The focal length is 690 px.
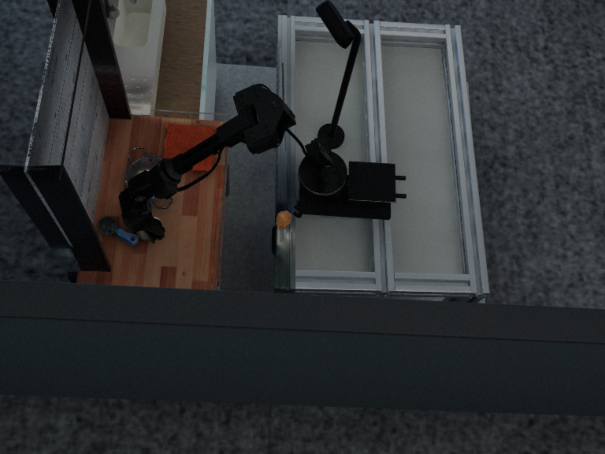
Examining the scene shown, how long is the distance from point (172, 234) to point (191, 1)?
683mm

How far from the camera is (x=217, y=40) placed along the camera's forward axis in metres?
2.233

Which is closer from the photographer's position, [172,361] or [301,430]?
[172,361]

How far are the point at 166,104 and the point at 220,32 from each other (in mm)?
711

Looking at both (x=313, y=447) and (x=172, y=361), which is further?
(x=313, y=447)

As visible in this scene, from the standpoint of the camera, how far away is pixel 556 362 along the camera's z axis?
1223 millimetres

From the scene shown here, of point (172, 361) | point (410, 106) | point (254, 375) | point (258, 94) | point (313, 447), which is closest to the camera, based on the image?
point (258, 94)

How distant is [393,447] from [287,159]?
0.839m

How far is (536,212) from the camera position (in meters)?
2.111

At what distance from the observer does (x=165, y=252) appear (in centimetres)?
136.3

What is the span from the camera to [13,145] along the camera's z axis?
2.030 metres

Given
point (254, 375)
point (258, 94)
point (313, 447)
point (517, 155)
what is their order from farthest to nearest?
point (517, 155)
point (313, 447)
point (254, 375)
point (258, 94)

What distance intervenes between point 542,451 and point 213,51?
4.574 ft

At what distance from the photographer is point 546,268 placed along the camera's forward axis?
2.045m

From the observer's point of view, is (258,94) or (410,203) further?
(410,203)

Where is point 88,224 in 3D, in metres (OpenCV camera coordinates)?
(-0.351, -0.005, 1.137)

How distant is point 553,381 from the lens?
140.9 centimetres

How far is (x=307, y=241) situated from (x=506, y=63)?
1.233 metres

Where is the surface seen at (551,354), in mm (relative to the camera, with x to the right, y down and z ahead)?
(418, 214, 1163)

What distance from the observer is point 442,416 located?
1.855m

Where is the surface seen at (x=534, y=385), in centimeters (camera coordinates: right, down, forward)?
(48.9, 33.4, 145.9)

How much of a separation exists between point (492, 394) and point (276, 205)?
666mm

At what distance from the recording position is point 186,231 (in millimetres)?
1384
